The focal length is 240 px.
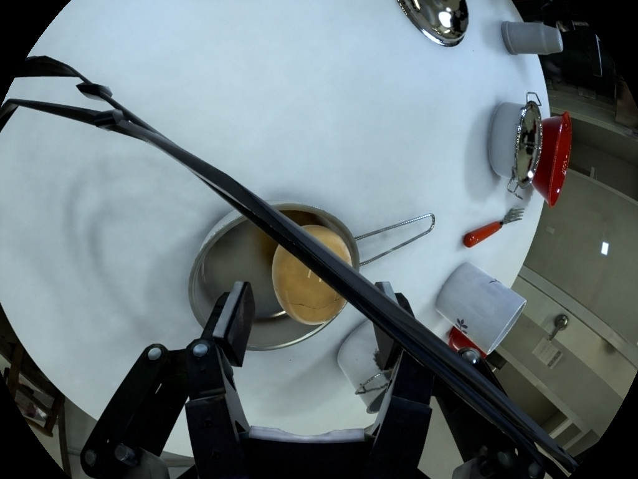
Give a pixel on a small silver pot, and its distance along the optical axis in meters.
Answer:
(502, 149), 0.177 meters

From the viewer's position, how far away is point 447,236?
8.71 inches

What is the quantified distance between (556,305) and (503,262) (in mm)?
1089

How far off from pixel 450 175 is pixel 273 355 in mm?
223

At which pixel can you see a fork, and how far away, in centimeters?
(470, 238), 22.9 centimeters

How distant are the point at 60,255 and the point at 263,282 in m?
0.138

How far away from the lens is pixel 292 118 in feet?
0.373

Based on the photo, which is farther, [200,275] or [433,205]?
[433,205]

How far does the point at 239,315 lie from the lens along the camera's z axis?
0.091m

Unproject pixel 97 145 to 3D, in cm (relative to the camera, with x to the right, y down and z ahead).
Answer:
(-10.9, -4.6, 7.4)

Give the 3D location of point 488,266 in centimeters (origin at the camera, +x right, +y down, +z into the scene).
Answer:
(28.3, 4.4, 32.5)

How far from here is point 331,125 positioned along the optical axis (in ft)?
0.407

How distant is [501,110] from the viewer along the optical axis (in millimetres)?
169

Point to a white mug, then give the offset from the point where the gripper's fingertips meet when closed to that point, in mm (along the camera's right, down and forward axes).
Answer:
(498, 310), offset (198, 52, 80)

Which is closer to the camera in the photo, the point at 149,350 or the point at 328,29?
the point at 149,350

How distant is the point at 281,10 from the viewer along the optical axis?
0.267ft

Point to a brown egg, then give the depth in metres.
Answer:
(328,312), 0.120 metres

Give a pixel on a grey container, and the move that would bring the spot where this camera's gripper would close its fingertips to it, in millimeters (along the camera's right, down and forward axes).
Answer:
(512,52), offset (230, -244, 30)

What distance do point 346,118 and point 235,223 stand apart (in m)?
0.087

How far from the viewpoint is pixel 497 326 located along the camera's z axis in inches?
7.55

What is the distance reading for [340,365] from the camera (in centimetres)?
22.1
